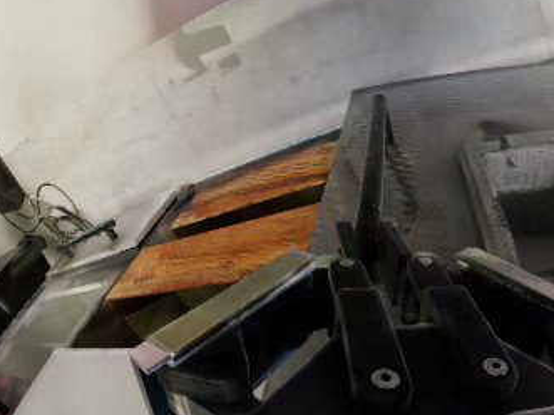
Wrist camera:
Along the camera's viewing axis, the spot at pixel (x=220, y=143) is 65.0 centimetres out.
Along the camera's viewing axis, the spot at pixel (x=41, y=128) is 74.0 centimetres out.
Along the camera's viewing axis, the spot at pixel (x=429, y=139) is 30.3 centimetres out.
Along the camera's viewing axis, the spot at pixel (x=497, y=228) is 17.2 centimetres out.
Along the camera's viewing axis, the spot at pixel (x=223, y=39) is 54.1 centimetres out.
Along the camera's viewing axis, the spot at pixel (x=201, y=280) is 38.4 centimetres out.
